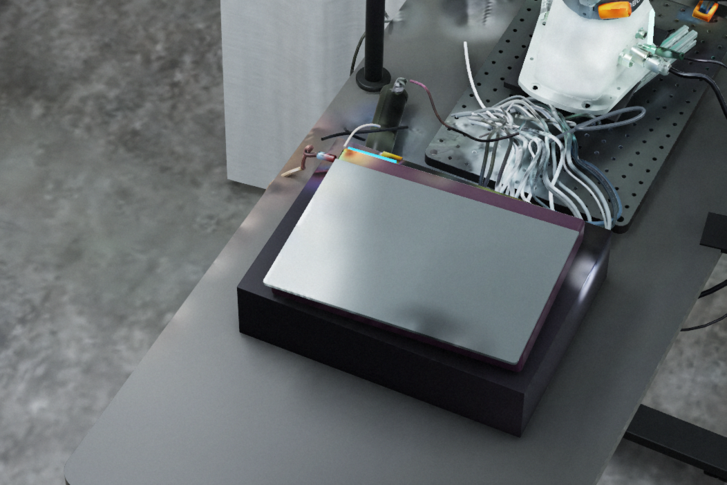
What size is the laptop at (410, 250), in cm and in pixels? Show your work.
Actual span ≈ 34.7 cm
Edge pixels: (301, 215), (555, 297)
Span in the image = √((555 - 301)² + (297 - 215)²) = 267 px
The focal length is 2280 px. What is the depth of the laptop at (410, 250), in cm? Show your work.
Depth = focal length × actual span / span in the image = 2280 × 34.7 / 267 = 296.3 cm
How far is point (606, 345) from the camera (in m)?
2.97
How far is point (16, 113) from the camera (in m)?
4.62
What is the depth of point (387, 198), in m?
2.97
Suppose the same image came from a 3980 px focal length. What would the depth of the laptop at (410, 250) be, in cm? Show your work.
Depth = focal length × actual span / span in the image = 3980 × 34.7 / 267 = 517.3 cm
